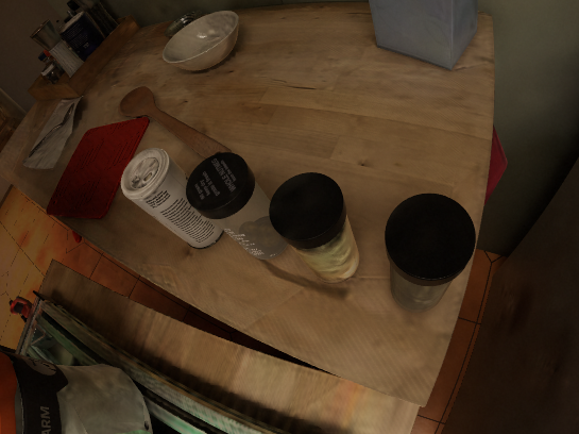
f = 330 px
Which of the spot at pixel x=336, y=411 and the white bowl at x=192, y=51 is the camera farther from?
The white bowl at x=192, y=51

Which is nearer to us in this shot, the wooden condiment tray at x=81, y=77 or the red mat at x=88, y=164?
The red mat

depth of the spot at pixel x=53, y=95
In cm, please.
70.6 centimetres

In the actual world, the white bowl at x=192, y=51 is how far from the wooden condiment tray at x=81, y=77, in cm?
35.2 centimetres

